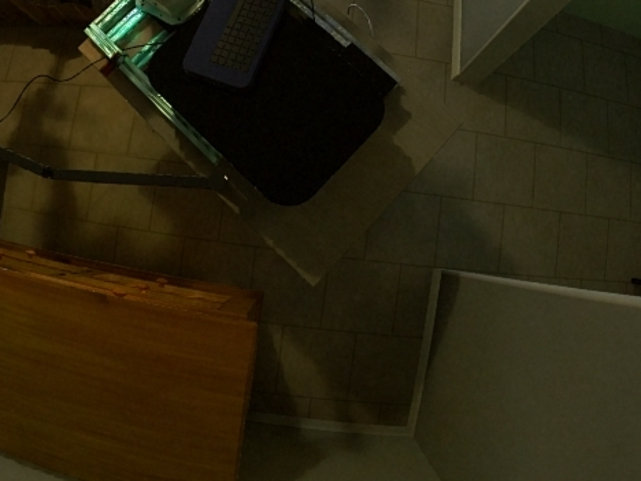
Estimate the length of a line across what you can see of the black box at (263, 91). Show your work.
Physical span ≈ 35.7 cm
Edges: (212, 146), (317, 35)
Span in the image = √((317 - 212)² + (146 - 35)²) = 153 px
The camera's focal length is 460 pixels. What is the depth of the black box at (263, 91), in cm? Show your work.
Distance from the camera = focal length × physical span / span in the image = 460 × 35.7 / 153 = 107.3 cm
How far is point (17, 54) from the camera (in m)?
1.97
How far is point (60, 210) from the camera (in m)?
1.89
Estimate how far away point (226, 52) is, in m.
1.02
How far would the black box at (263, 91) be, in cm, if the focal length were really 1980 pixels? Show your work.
Distance from the camera = focal length × physical span / span in the image = 1980 × 35.7 / 153 = 462.0 cm
